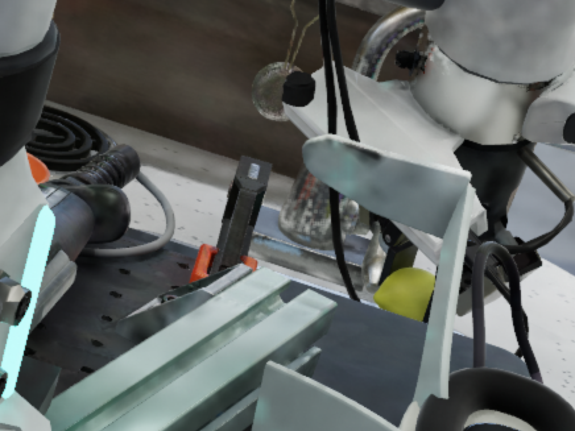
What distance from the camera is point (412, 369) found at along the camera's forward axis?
100.7 centimetres

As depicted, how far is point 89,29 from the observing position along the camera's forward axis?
60.53 inches

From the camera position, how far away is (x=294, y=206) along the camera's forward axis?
1.41m

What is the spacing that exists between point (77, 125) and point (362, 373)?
0.54 m

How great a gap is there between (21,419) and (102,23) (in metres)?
0.85

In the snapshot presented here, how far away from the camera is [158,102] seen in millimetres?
1554

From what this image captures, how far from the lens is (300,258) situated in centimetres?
141.4

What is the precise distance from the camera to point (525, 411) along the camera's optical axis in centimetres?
84.3

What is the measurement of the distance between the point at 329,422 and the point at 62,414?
12.8 cm

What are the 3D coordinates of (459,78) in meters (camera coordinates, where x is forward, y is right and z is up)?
(1.147, 0.093, 0.074)

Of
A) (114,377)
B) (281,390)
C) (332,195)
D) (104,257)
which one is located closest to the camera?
(281,390)

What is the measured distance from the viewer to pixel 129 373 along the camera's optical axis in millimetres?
812

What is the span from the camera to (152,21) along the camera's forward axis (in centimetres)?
153.1

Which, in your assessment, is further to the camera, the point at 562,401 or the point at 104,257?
the point at 104,257

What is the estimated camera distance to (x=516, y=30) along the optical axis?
3.663 feet

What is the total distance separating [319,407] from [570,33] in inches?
19.55

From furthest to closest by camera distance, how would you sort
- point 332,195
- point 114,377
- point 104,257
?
point 332,195 > point 104,257 > point 114,377

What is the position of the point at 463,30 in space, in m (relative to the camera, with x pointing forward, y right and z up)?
(1.132, 0.094, 0.098)

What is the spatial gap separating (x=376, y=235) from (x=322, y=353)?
421 millimetres

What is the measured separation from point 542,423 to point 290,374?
0.18 meters

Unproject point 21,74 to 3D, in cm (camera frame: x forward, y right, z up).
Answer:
(63.9, -8.0, 4.2)

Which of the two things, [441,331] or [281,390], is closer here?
[281,390]
